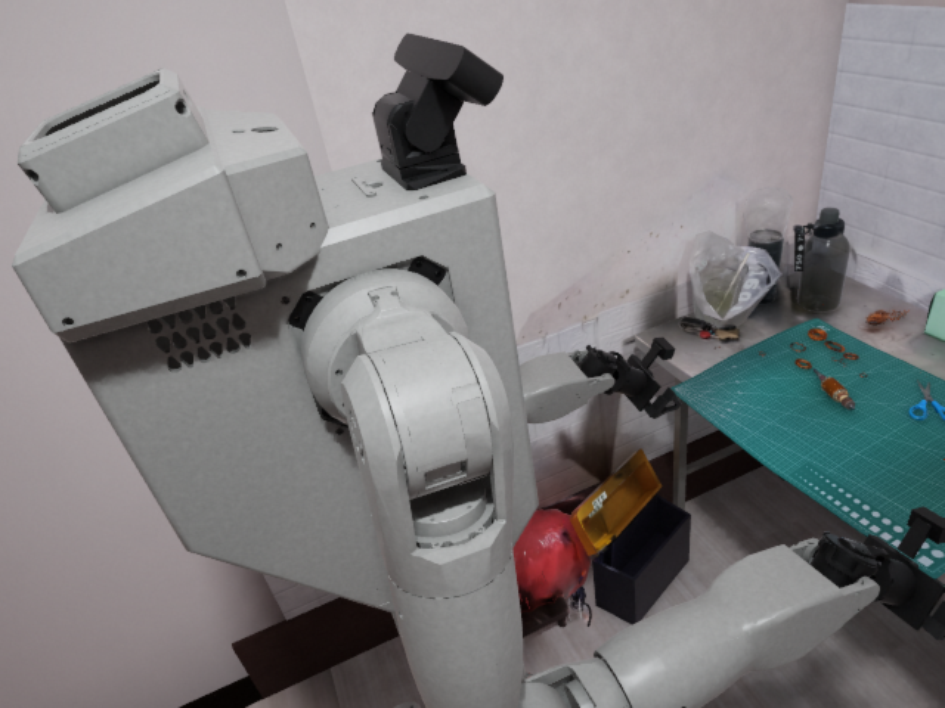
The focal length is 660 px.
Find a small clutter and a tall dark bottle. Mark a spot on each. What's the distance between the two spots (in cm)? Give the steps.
Small clutter: at (706, 328), depth ~ 167.8 cm
Tall dark bottle: at (815, 264), depth ~ 161.9 cm
Gap across the image ~ 29.2 cm
Depth gap = 167.8 - 161.9 = 5.9 cm
Total distance = sqrt(gap across the image**2 + depth gap**2) = sqrt(29.2**2 + 5.9**2) = 29.8 cm
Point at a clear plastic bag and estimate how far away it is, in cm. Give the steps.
Position in the image: (756, 288)
Opposite edges: (714, 325), (742, 246)
Span in pixels = sqrt((742 - 714)**2 + (325 - 246)**2) = 84 px
Actual span ~ 21.1 cm
Depth = focal length * actual span / span in pixels = 660 * 21.1 / 84 = 165.8 cm
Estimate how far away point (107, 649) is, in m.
1.617
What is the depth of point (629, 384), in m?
1.270
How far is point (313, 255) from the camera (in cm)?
55.6
